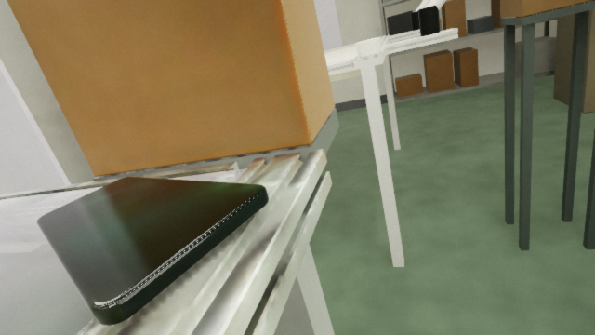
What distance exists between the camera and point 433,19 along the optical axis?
3.419 ft

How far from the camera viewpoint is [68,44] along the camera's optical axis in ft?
0.857

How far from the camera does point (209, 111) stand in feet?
0.827

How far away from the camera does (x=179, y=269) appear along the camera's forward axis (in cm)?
12.2

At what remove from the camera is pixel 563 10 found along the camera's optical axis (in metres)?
0.793

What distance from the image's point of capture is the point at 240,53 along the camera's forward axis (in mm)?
226

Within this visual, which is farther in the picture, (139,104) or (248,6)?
(139,104)

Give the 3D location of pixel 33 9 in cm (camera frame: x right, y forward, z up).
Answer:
(-21.7, 25.6, 12.9)

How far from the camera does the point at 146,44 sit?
0.242m

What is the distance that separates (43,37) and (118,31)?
7.9cm

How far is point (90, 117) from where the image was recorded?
28.8 cm

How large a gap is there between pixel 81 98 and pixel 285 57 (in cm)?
19.8

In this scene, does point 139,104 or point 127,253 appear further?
point 139,104

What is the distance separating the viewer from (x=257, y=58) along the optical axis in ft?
0.734

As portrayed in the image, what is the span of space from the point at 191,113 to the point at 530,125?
1.030 meters

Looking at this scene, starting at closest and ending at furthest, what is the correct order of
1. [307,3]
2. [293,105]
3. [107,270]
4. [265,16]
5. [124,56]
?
[107,270], [265,16], [293,105], [124,56], [307,3]

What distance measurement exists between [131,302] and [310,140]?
0.164 m

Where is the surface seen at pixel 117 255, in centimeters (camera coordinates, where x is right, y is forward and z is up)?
(-7.7, 13.4, -3.8)

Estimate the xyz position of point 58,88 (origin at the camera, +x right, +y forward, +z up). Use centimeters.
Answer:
(-21.8, 28.4, 7.2)

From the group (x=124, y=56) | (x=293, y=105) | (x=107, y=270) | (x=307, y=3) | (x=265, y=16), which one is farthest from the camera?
(x=307, y=3)

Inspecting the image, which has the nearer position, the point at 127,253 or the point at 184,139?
the point at 127,253

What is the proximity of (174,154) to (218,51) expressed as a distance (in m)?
0.103

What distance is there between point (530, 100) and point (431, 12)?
0.414 meters
